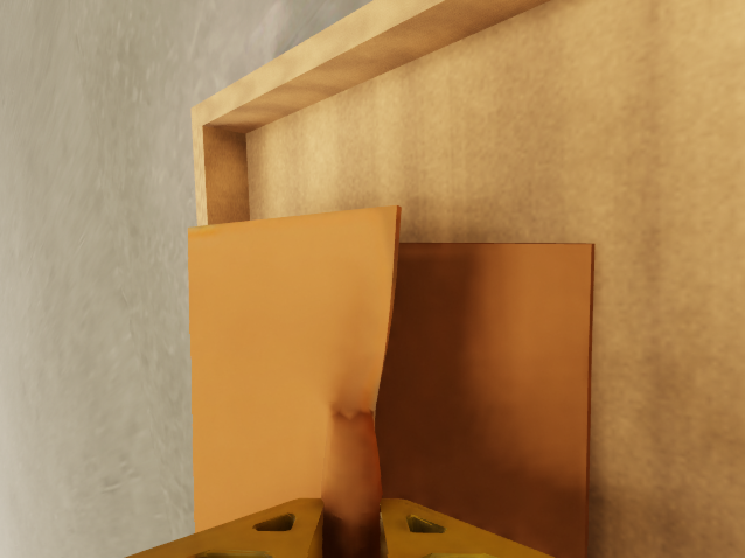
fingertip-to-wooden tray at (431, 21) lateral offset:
Right 1.6 cm.
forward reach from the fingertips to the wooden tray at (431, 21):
6.0 cm.
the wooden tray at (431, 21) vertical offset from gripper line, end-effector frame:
Up 8.3 cm.
